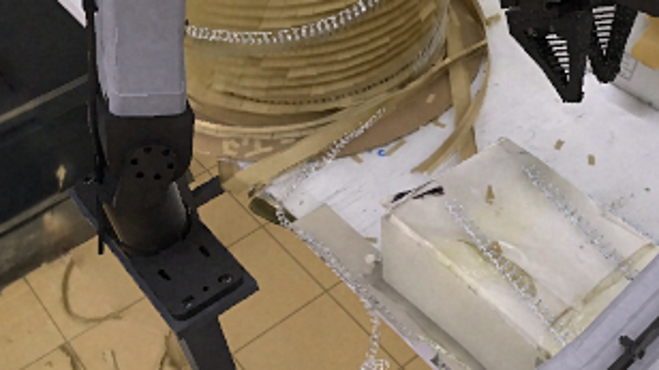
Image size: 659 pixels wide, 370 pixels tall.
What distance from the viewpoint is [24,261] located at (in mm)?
1822

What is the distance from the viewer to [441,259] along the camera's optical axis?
54.3cm

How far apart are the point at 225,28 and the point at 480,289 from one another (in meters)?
0.407

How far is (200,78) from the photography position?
0.807m

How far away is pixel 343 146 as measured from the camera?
79.5 centimetres

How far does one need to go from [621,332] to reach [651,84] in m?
0.611

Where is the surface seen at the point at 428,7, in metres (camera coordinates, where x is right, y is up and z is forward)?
(0.120, 0.204, 0.812)

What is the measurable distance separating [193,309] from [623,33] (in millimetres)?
410

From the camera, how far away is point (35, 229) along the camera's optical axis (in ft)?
6.131

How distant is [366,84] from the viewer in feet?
2.646

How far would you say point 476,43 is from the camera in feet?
3.037

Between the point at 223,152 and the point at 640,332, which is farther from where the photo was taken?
the point at 223,152

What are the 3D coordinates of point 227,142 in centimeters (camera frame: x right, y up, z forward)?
(-12.3, 4.6, 81.1)

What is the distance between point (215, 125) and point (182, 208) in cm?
26.0

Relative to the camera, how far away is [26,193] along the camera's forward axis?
6.149ft
